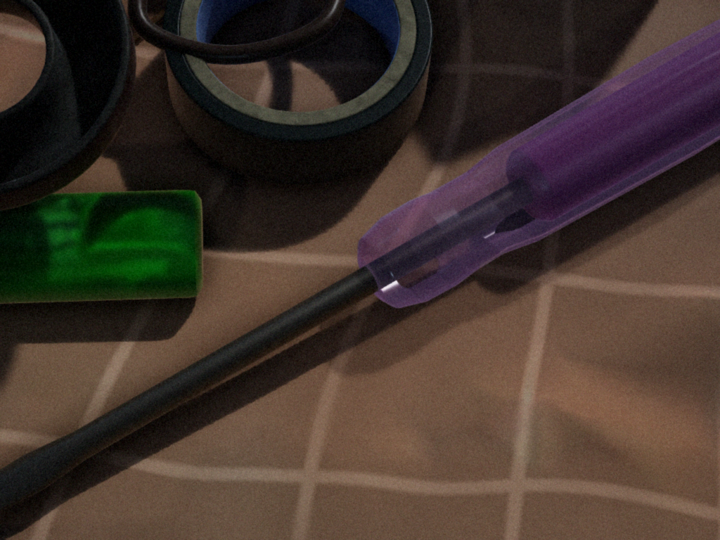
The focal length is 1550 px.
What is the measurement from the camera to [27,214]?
31.4 cm

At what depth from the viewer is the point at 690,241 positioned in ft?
1.078

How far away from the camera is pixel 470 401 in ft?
1.021

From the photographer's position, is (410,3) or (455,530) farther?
(410,3)

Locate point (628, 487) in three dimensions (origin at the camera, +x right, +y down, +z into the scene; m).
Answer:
(0.052, 0.043, 0.304)

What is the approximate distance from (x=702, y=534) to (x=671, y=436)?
0.021 metres

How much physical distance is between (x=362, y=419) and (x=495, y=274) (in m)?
0.043

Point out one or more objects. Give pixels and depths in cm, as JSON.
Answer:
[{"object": "purple screwdriver", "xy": [591, 156], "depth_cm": 31.5}, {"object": "power cord", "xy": [136, 16], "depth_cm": 32.6}, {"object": "tape roll", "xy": [348, 138], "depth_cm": 32.0}]

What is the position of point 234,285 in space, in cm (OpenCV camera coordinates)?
(-2.6, 0.3, 32.1)

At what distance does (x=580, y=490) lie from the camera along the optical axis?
0.995 feet

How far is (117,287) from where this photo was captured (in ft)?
1.018

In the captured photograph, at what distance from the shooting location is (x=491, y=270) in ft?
1.066

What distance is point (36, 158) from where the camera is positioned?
0.964 ft

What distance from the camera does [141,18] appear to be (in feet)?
1.071

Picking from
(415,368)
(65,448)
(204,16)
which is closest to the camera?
(65,448)

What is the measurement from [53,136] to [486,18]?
0.360 feet

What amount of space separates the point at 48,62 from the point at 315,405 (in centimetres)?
8.4

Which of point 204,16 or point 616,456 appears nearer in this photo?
point 616,456
